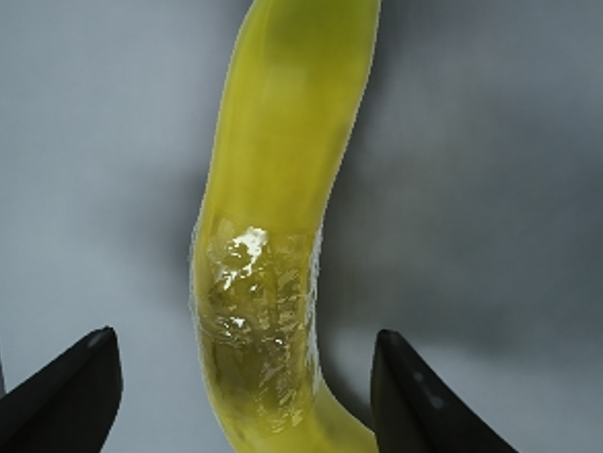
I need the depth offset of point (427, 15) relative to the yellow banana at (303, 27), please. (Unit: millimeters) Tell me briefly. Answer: About 25 millimeters further away.
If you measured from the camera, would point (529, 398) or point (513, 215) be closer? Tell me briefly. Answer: Point (513, 215) is closer.
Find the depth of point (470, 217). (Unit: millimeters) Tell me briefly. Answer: Its depth is about 117 millimeters.
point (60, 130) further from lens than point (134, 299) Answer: no
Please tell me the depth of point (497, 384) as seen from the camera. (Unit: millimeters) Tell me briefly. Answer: Around 137 millimeters.
